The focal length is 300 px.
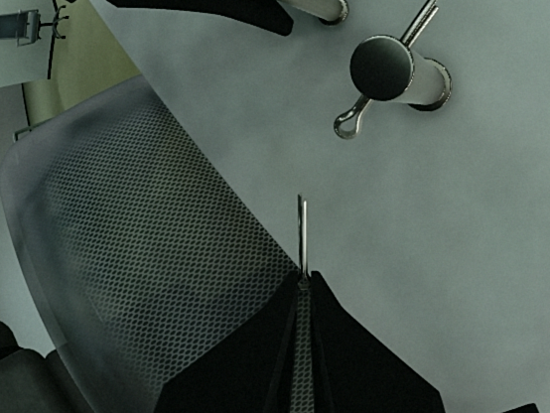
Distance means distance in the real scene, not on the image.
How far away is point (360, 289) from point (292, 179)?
80mm

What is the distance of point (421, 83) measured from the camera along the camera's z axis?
0.074 meters

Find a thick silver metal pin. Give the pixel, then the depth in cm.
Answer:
(389,81), 7.0 cm

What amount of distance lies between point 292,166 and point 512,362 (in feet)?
0.597

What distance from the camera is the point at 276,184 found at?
192 millimetres

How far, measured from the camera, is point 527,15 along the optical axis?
2.95 inches

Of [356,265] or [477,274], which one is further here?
[356,265]

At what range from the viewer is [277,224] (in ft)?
0.663

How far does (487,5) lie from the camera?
0.085 m

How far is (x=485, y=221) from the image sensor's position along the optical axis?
0.116m

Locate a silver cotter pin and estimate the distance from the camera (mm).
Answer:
(300, 262), 109 mm

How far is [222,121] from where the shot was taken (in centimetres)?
20.7

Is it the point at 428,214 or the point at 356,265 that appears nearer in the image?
the point at 428,214

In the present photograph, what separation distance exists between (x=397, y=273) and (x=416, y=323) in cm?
3.5

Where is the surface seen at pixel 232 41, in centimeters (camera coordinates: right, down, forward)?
(-3.0, -11.1, 18.0)

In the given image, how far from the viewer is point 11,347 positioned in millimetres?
274

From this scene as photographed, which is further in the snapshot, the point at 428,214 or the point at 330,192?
the point at 330,192

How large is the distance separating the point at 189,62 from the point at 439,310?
9.69 inches

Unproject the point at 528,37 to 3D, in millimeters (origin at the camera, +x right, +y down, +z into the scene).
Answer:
(104, -73, 79)
